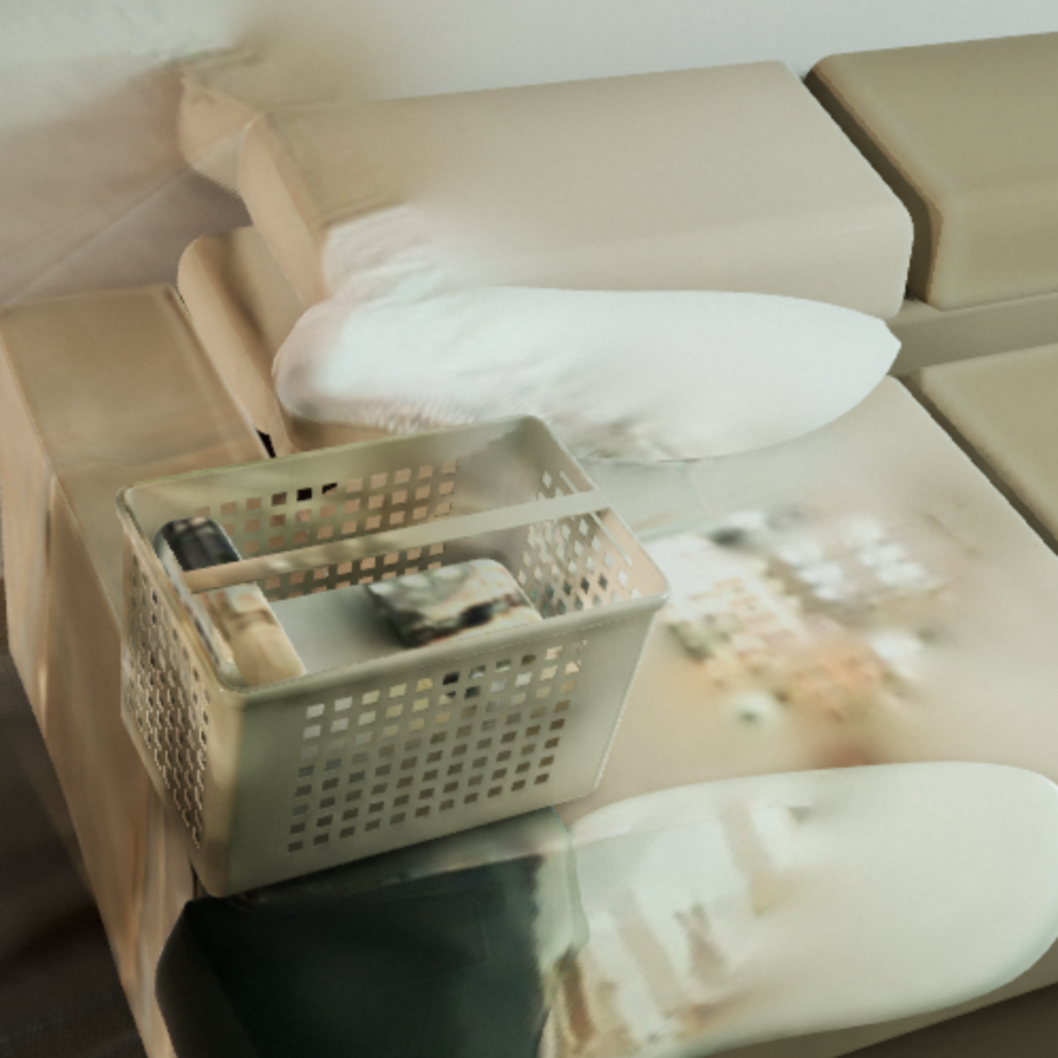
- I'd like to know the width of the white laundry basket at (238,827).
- About 0.53 meters
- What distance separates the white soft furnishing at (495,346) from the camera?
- About 2.18 meters
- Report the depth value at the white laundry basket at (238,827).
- About 1.65 meters
